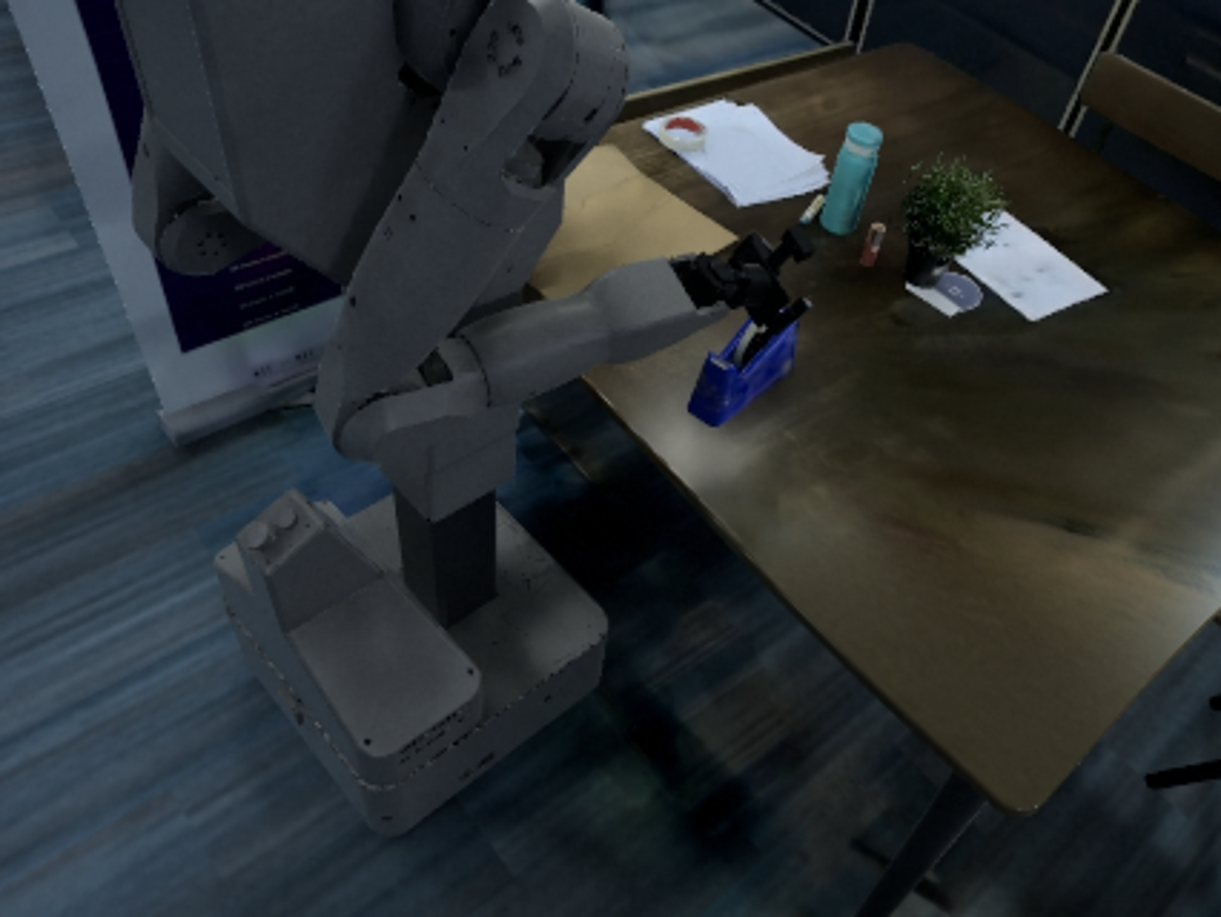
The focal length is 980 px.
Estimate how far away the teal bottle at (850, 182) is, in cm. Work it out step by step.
Physical size ≈ 16.7 cm
Endpoints: (835, 234), (860, 149)
Size in the image = √((860 − 835)² + (234 − 149)²) = 89 px
Depth = focal length × physical size ÷ size in the image = 980 × 16.7 ÷ 89 = 183.9 cm
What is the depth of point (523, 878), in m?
1.713
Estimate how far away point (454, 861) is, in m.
1.712
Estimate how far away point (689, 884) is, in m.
1.754
